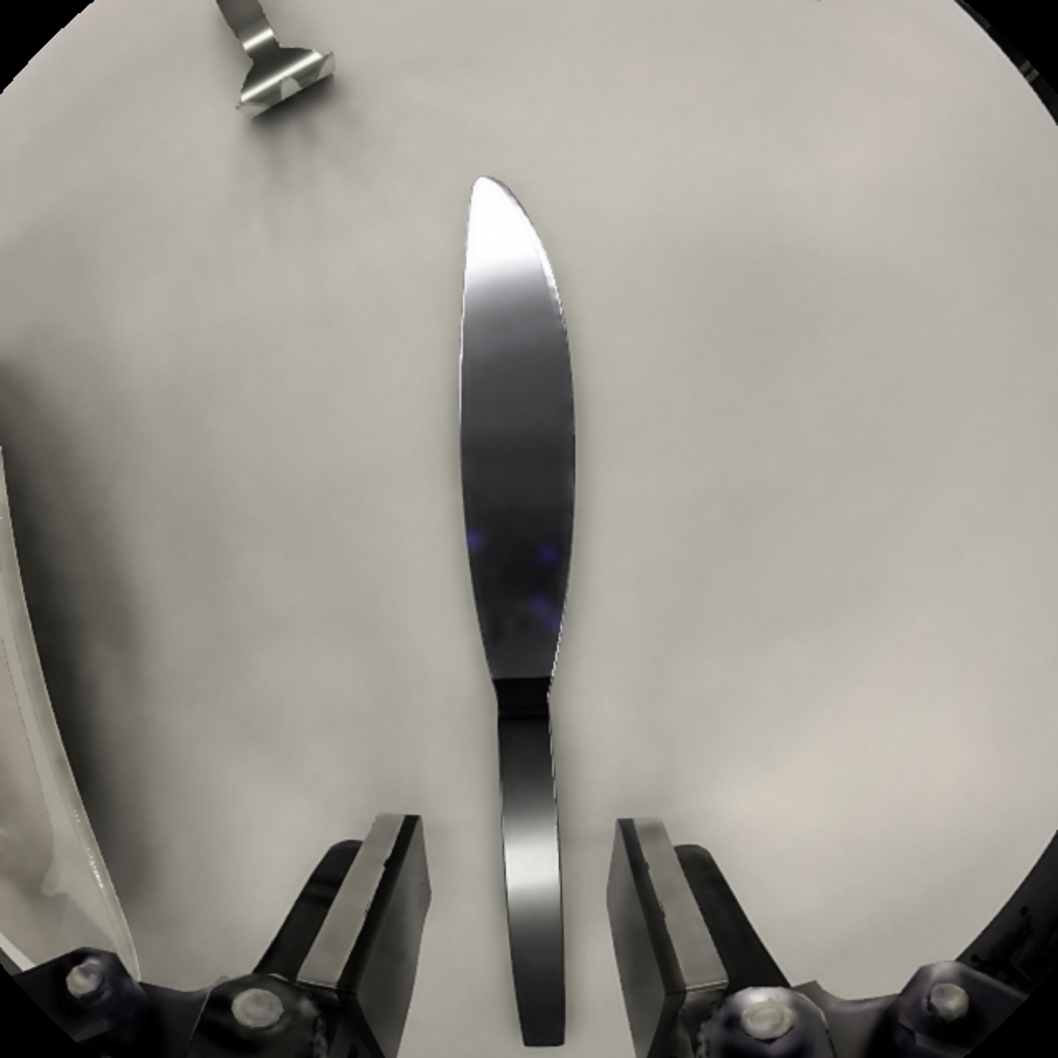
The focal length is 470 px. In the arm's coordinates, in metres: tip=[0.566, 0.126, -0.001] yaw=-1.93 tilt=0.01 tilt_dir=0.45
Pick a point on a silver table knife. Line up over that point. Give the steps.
Silver table knife: at (536, 404)
Where the gripper would land: (520, 846)
Error right in the image ≈ 0.003 m
Error up in the image ≈ 0.075 m
Image right, in the arm's axes = (cos(yaw), sin(yaw)) = (cos(-1.93), sin(-1.93)) = (-0.352, -0.936)
Image up, in the arm's axes = (-sin(yaw), cos(yaw)) = (0.936, -0.352)
Move = error right × image right + error up × image up = 0.003 × (-0.352, -0.936) + 0.075 × (0.936, -0.352) = (0.069, -0.029) m
New position = tip + move = (0.566, 0.126) + (0.069, -0.029) = (0.635, 0.097) m
Length of the move = √(0.069² + (-0.029)²) = 0.075 m
Lined up before the move (within 0.02 m)? 0.075 ≥ 0.02, so no
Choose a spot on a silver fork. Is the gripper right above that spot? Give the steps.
Silver fork: at (266, 76)
Where the gripper would land: (520, 846)
Error right in the image ≈ -0.067 m
Error up in the image ≈ 0.175 m
Image right, in the arm's axes = (cos(yaw), sin(yaw)) = (cos(-1.93), sin(-1.93)) = (-0.352, -0.936)
Image up, in the arm's axes = (-sin(yaw), cos(yaw)) = (0.936, -0.352)
Move = error right × image right + error up × image up = -0.067 × (-0.352, -0.936) + 0.175 × (0.936, -0.352) = (0.187, 0.001) m
New position = tip + move = (0.566, 0.126) + (0.187, 0.001) = (0.753, 0.127) m
Length of the move = √(0.187² + 0.001²) = 0.187 m
Lined up (within 0.02 m)? 0.187 ≥ 0.02, so no
